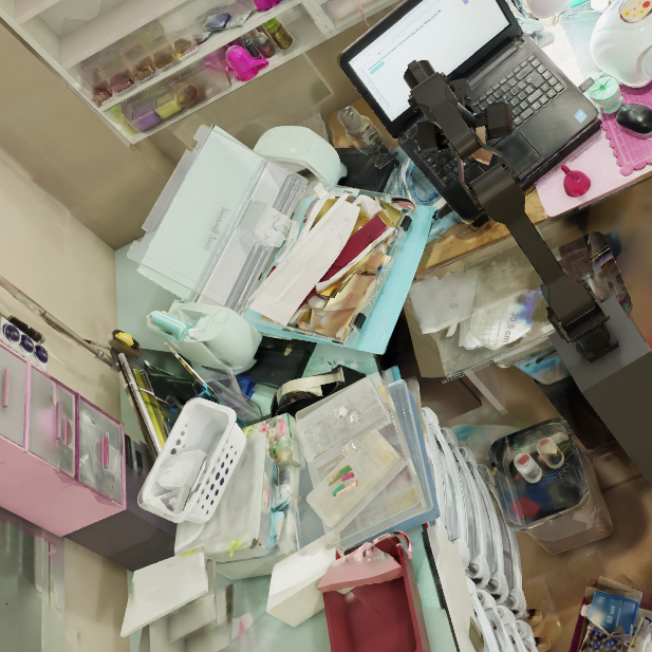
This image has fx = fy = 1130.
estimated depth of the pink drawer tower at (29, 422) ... 1.91m.
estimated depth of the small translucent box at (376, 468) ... 1.94m.
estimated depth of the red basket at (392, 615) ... 1.94m.
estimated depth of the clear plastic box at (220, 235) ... 2.36m.
